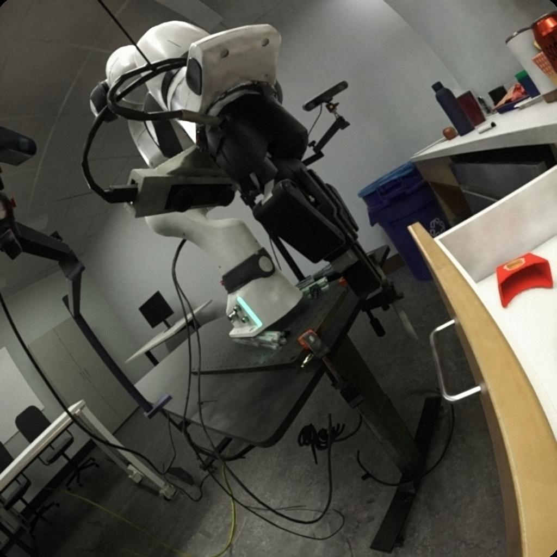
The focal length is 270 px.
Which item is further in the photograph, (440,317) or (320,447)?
(440,317)

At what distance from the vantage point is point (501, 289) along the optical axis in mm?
271

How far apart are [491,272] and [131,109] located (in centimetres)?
45.9

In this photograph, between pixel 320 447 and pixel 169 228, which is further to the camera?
pixel 169 228

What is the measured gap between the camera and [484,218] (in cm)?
29.4

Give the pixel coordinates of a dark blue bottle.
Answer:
(464,123)

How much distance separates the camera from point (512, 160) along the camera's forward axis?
355 millimetres

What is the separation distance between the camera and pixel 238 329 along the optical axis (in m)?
0.647

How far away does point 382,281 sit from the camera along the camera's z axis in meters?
0.563

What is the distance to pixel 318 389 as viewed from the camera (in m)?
1.565

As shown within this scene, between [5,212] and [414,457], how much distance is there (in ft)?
3.368

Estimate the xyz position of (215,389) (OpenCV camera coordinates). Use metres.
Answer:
(-0.135, 0.237, 0.531)

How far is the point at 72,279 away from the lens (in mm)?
322

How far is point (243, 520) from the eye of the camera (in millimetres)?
866

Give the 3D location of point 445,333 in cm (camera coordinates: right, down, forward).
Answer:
(90.4, 29.6, 124.0)

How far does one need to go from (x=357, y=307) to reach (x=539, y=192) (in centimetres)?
38.1

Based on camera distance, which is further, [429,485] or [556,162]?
[429,485]

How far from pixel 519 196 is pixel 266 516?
1.349 meters
